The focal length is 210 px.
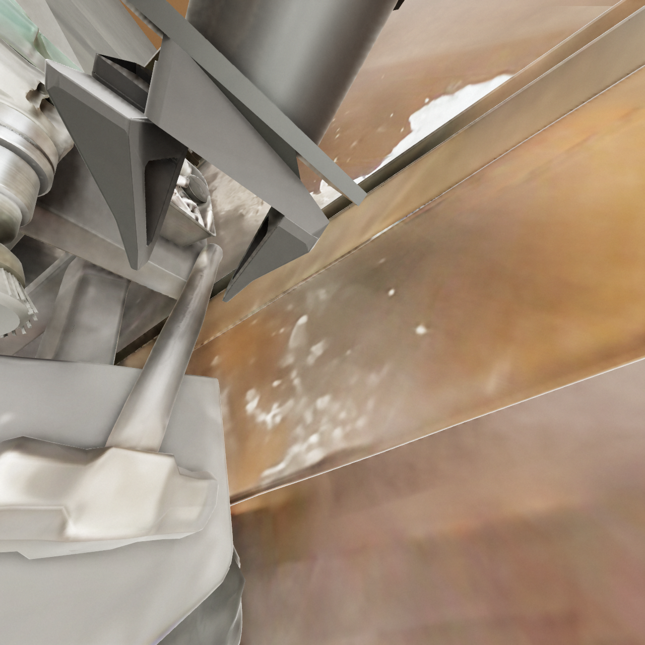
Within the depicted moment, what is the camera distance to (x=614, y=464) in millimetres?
205

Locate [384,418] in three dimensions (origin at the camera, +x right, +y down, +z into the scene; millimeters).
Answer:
(57, 89, 196)

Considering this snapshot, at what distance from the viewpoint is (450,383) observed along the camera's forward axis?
184 mm

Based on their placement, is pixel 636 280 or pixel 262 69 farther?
pixel 636 280

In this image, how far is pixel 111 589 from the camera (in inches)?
4.65

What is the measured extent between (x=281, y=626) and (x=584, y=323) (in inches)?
18.26

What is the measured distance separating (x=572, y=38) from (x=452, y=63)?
27.9 cm

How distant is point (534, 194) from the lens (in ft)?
0.681

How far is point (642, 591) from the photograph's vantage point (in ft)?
0.577

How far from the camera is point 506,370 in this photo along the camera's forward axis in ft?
0.562

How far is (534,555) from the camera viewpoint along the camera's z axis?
0.673 feet

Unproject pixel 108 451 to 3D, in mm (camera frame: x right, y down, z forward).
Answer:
(-118, 71, 117)

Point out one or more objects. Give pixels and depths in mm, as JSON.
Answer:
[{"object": "sledgehammer", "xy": [117, 504], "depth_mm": 110}]

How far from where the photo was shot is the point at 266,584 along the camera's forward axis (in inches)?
11.31

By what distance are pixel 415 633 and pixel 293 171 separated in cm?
41.6

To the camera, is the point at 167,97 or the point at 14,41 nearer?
the point at 167,97

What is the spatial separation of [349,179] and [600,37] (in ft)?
1.033

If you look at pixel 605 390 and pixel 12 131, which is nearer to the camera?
pixel 12 131
